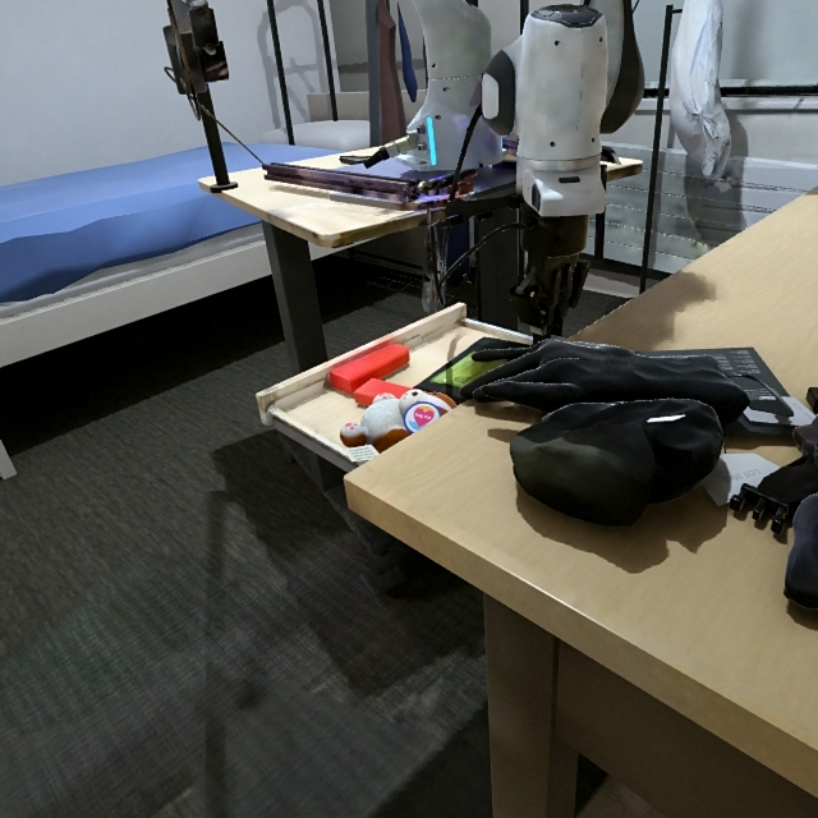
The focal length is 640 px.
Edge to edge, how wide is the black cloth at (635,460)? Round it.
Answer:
13 cm.
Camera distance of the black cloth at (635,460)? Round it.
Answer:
40 cm.
